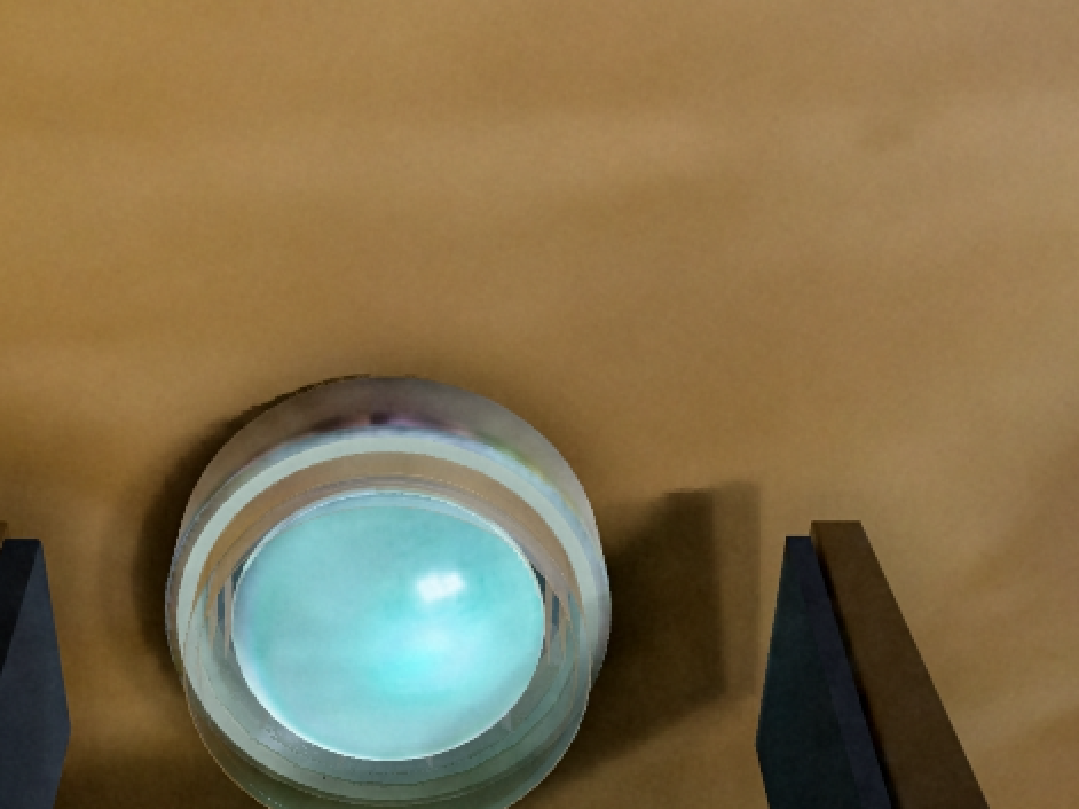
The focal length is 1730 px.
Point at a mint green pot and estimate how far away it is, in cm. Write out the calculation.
Location: (470, 640)
Endpoints: (183, 646), (588, 646)
Span in pixels = 588 - 183 = 405 px
Actual span: about 3.4 cm
Depth = focal length * actual span / span in pixels = 1730 * 3.4 / 405 = 14.5 cm
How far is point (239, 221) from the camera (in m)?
0.15
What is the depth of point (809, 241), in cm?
15.0
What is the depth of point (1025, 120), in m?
0.15
